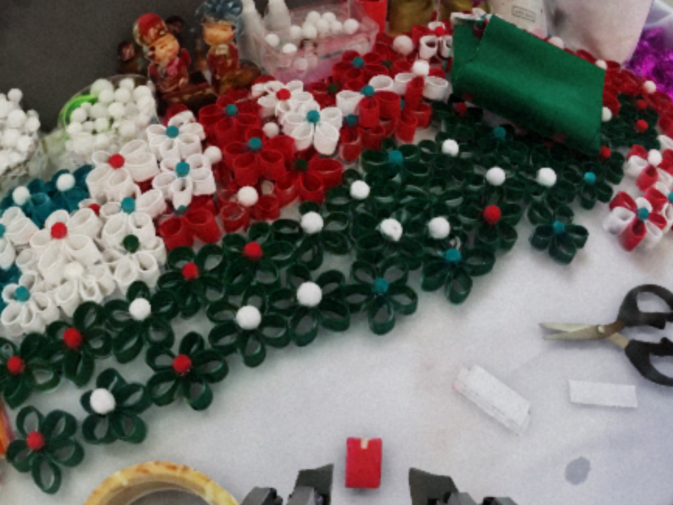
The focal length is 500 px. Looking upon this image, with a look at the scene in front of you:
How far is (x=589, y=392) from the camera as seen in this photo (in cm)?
25.9

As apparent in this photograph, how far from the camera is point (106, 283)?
0.943 feet

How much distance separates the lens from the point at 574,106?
348 millimetres

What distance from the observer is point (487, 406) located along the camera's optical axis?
10.06 inches

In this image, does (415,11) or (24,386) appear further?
(415,11)

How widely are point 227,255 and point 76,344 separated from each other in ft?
0.351

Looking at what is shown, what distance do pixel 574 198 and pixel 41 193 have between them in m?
0.391

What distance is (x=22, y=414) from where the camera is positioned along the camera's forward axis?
0.787ft

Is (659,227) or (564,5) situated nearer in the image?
(659,227)

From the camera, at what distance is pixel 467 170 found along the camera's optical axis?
1.158 ft

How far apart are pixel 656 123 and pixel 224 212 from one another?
15.96 inches

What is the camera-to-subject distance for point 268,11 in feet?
1.372

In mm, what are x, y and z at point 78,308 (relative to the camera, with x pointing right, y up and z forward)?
(-156, -31, 277)

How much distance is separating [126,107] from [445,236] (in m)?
0.263

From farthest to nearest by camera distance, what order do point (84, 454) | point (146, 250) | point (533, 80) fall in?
point (533, 80) → point (146, 250) → point (84, 454)

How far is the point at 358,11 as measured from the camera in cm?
43.0

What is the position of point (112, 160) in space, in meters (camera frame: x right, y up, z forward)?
(-0.153, 0.066, 0.321)

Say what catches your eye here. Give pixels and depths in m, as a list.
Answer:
- flower (184, 387): 0.251 m
- yellow tape roll (101, 504): 0.203 m
